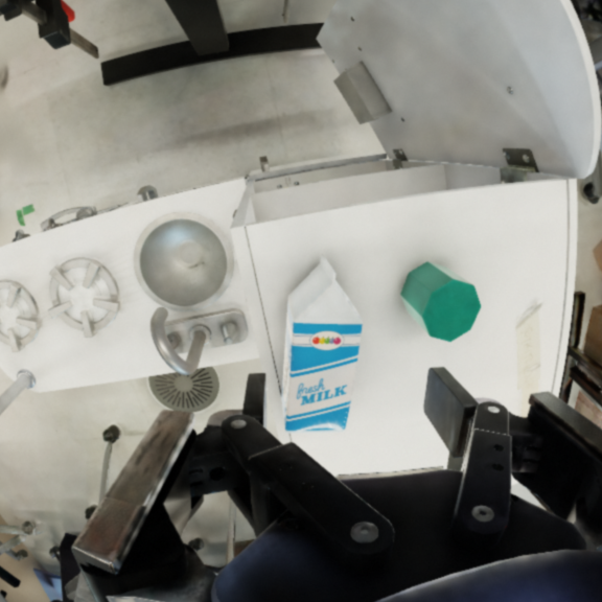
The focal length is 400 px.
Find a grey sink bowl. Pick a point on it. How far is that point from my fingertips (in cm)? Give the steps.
Where the fingertips would meet: at (345, 381), depth ~ 16.8 cm
Grey sink bowl: at (191, 253), depth ~ 69.5 cm
Ahead = object depth - fingertip depth = 69.5 - 16.8 = 52.7 cm
Right of the fingertips ~ -15.8 cm
Down from the fingertips ~ -12.9 cm
Straight-line distance = sqrt(ahead**2 + right**2 + down**2) = sqrt(52.7**2 + (-15.8)**2 + (-12.9)**2) = 56.5 cm
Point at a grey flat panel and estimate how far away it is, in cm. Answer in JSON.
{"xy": [369, 157], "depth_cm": 65.5}
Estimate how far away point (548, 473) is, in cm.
9.5
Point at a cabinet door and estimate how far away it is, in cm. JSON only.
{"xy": [452, 7], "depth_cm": 23.1}
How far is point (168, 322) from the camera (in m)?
0.660
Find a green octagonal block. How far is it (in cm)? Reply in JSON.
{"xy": [446, 320], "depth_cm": 21.8}
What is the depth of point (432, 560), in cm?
6.3
